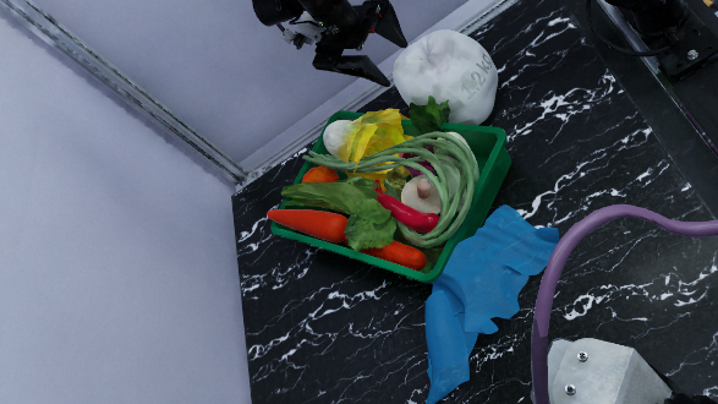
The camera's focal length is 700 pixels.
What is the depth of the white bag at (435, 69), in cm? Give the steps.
Physical size ≈ 15.9 cm
Edge pixels: (399, 55), (495, 94)
Apparent size = √((495 - 399)² + (94 - 55)²) = 104 px
Depth = focal length × physical size / apparent size = 700 × 15.9 / 104 = 107.0 cm
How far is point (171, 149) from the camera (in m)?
1.356
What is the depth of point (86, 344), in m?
0.900
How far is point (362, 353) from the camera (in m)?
1.022
